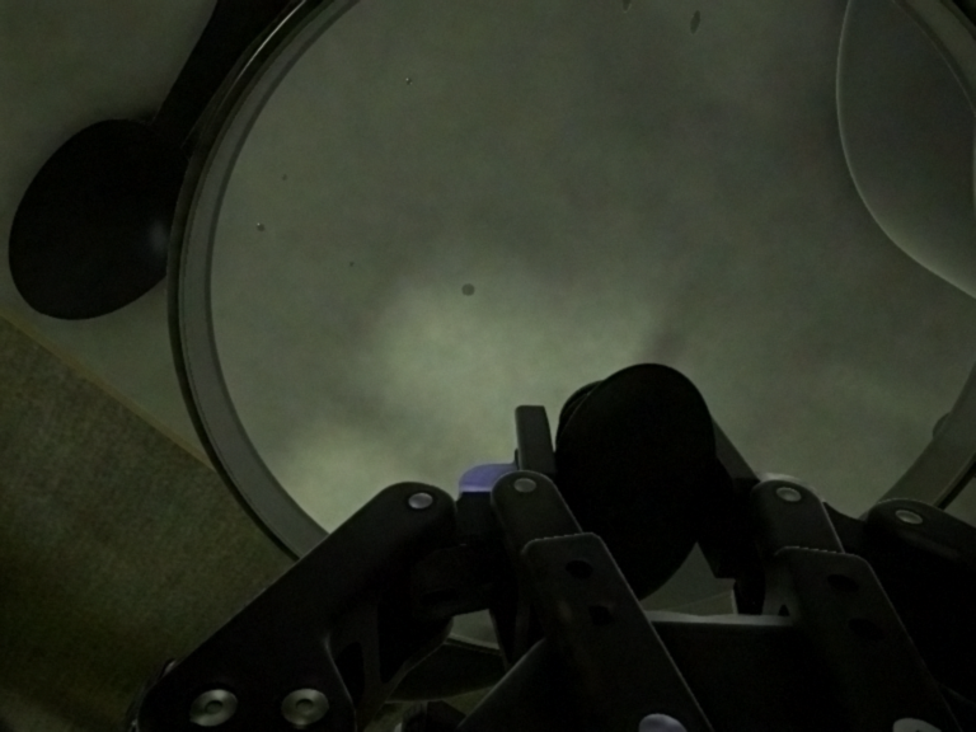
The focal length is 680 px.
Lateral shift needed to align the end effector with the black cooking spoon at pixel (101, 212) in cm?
Left: 20.4 cm.

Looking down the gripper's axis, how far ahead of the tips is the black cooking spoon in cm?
~15.9 cm.

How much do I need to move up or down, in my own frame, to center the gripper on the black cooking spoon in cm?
Up: 3.5 cm.

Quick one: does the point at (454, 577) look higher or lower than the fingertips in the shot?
Lower.

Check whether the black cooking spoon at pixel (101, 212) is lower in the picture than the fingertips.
No.

